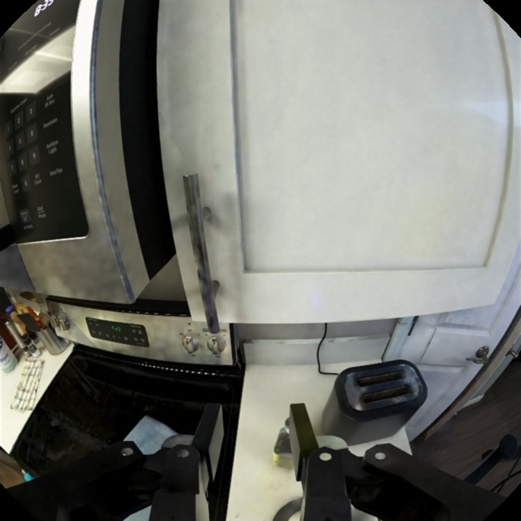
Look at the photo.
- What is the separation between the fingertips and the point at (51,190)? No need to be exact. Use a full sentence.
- Measured from the fingertips, the point at (51,190) is 0.21 m away.
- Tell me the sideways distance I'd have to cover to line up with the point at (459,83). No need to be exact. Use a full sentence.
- I need to move sideways to line up with the point at (459,83), and the move is 0.20 m to the right.
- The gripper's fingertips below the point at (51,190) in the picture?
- Yes.
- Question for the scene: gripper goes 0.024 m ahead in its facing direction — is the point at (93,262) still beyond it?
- yes
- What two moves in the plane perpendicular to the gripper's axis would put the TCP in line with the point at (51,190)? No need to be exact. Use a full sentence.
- To center the point at (51,190) on the tool axis, the gripper moves 0.16 m to the left and 0.14 m up.
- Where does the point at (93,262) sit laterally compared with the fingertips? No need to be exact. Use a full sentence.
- Laterally, the point at (93,262) lies away from the gripper tips by 0.13 m to the left.
